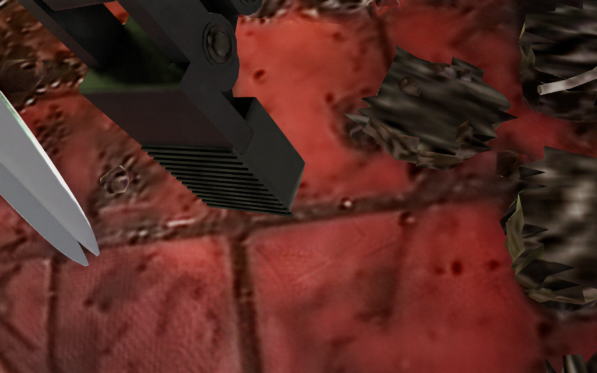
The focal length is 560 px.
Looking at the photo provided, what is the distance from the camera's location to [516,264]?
12.5cm

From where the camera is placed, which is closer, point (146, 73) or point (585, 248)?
point (146, 73)

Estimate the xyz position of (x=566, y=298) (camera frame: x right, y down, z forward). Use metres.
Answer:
(0.055, 0.023, 0.116)

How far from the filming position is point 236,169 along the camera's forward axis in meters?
0.076

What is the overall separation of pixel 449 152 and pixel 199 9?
7.7 centimetres

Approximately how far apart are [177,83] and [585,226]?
0.293ft

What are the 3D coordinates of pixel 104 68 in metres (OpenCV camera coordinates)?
(-0.025, -0.015, 0.072)

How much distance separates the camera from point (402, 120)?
5.28 inches

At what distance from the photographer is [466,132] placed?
0.412ft

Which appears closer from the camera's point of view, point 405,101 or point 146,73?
point 146,73

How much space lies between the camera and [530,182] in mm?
116

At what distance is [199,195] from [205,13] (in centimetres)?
3.4

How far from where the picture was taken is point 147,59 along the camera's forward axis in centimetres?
6.8

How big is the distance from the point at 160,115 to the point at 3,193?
3.82 inches

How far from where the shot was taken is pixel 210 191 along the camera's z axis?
87 millimetres

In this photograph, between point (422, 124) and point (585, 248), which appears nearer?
point (585, 248)

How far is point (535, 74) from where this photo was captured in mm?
138
